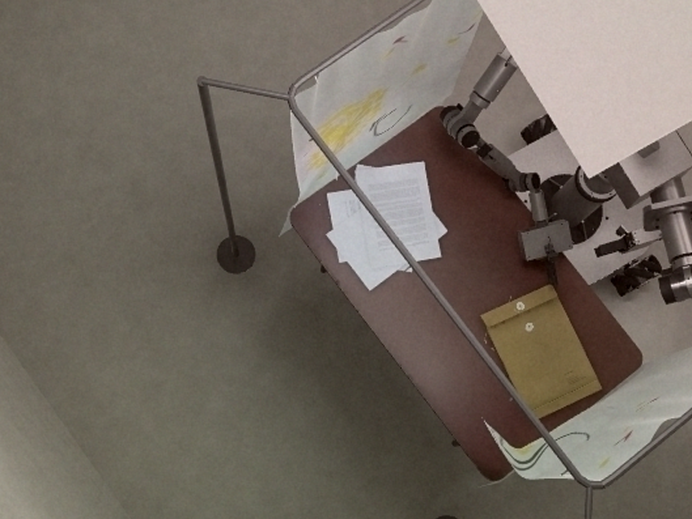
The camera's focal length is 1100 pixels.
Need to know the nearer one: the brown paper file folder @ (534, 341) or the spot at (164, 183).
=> brown paper file folder @ (534, 341)
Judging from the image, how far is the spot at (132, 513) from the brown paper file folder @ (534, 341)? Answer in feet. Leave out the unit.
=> 5.0
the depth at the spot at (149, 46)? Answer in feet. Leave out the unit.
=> 13.4
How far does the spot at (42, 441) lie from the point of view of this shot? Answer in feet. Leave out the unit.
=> 10.5
